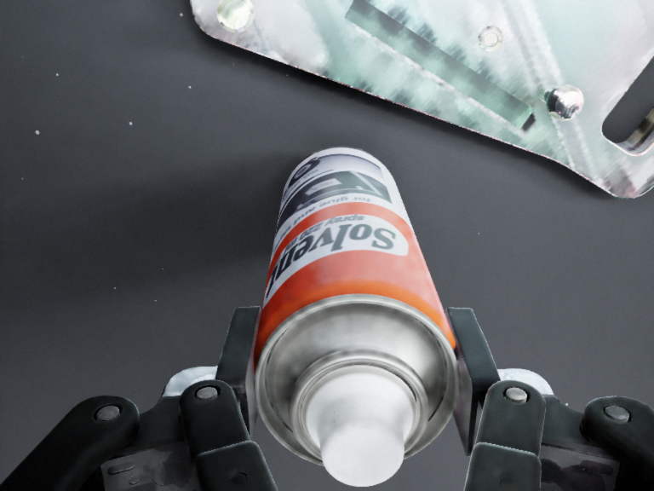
<question>Estimate how far from the lens point (x=471, y=330) is. In cm, please. Format: JSON</question>
<answer>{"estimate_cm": 15.9}</answer>
<question>what's the gap in depth from point (x=227, y=459) to point (x=330, y=139)
In cm, please. Format: JSON</question>
<answer>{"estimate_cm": 19.1}</answer>
<question>How far into the scene is point (x=606, y=243), counting from the camera? In cm, please. Format: JSON</question>
<answer>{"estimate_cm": 31.8}</answer>
<question>Is point (x=39, y=163) or is point (x=356, y=314) the farther one from the camera? Format: JSON</question>
<answer>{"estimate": "point (x=39, y=163)"}</answer>
<question>What's the range from the camera to point (x=259, y=268)? In cm, please. Format: JSON</question>
<answer>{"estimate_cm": 32.5}</answer>
<question>Using depth, how far is point (x=356, y=314) from point (x=330, y=139)? In cm, please. Format: JSON</question>
<answer>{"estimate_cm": 16.7}</answer>
<question>Give me the direct distance from point (x=227, y=459) to point (x=39, y=163). In cm, please. Format: JSON</question>
<answer>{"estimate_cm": 24.5}</answer>
<question>What's the distance between point (x=259, y=268) and point (x=471, y=330)? In cm, please. Format: JSON</question>
<answer>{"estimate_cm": 18.2}</answer>
